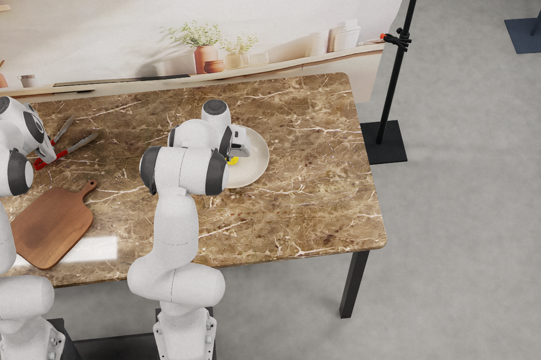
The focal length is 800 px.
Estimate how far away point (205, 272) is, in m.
2.07
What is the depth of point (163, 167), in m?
1.92
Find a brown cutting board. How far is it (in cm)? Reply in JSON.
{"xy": [46, 224], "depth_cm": 255.6}
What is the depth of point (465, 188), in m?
3.53
